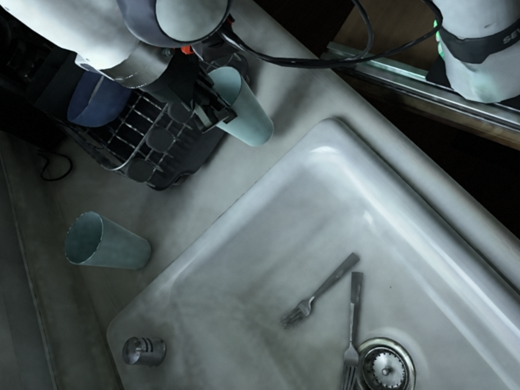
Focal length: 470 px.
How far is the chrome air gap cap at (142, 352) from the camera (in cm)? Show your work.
Real size ≈ 6.7 cm
Opposite edges: (122, 352), (166, 352)
Apparent size = 166 - 122 = 44 px
Distance from the camera = focal length × real size / apparent size = 470 × 6.7 / 44 = 71.6 cm
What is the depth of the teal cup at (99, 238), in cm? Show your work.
Real size ≈ 13.9 cm
Opposite edges: (66, 236), (148, 243)
Apparent size = √((148 - 66)² + (243 - 236)²) = 82 px
Distance from the camera = focal length × real size / apparent size = 470 × 13.9 / 82 = 79.7 cm
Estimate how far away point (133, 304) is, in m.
0.818
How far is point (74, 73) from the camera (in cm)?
98.4
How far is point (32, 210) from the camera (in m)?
1.001
